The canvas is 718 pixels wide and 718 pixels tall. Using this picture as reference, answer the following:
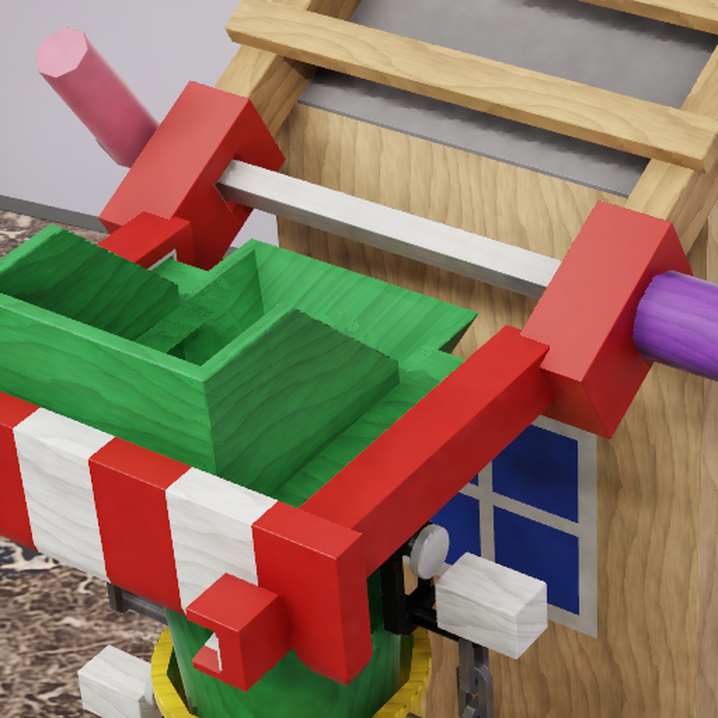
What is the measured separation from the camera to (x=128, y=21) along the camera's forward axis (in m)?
1.132

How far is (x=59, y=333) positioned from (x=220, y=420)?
3.5 cm

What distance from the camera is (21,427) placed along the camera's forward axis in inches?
17.53

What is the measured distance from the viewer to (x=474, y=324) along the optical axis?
1.837 ft

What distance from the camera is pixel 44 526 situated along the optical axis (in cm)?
45.5

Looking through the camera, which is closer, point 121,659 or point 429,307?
point 429,307

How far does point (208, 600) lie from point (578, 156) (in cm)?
15.3

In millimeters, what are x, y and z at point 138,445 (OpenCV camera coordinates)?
(-40, 16, 443)

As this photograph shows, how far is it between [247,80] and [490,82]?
0.060 meters

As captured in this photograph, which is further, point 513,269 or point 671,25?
point 671,25

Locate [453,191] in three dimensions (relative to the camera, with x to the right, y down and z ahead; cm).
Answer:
(2.1, -3.7, 54.3)

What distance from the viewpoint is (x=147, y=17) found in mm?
1126

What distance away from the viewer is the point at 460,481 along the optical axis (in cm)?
46.2

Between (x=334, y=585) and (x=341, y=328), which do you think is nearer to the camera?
(x=334, y=585)

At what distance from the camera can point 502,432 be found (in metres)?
0.470

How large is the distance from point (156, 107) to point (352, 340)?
0.709 m

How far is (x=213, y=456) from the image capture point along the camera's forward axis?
1.416ft
